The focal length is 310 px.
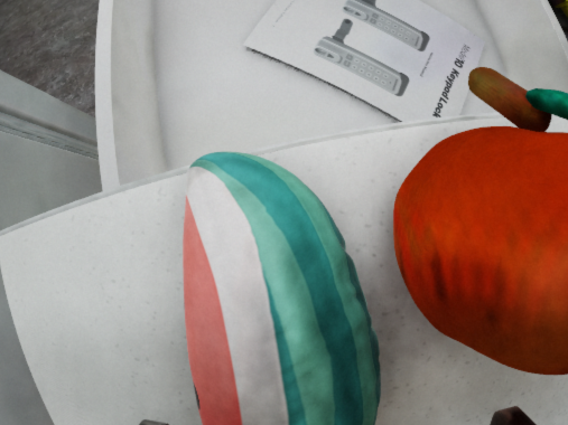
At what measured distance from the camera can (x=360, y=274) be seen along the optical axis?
0.103 m

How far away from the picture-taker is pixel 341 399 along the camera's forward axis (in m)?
0.062

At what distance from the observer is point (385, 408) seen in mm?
101

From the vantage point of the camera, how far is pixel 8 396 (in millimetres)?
129

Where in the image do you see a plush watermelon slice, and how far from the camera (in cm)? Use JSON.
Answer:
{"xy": [309, 305], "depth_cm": 6.3}

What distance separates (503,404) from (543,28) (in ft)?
1.024

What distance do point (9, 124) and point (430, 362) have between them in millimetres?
343

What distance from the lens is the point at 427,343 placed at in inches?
4.00

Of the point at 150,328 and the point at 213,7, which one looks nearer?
the point at 150,328

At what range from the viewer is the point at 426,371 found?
0.101 metres

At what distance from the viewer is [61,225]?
0.107 metres

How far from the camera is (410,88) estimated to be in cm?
26.2

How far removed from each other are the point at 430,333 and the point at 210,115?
24.7cm

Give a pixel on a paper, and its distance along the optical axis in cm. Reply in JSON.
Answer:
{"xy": [424, 62], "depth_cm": 26.4}

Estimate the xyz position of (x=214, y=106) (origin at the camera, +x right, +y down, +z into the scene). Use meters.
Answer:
(-0.064, -0.096, 0.271)

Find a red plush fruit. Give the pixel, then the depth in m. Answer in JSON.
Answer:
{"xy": [480, 211], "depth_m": 0.048}

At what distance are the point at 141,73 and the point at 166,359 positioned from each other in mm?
234

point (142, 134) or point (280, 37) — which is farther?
point (280, 37)

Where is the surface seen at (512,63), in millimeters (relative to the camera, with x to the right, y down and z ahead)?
(241, -167, 249)

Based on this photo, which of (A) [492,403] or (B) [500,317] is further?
(A) [492,403]
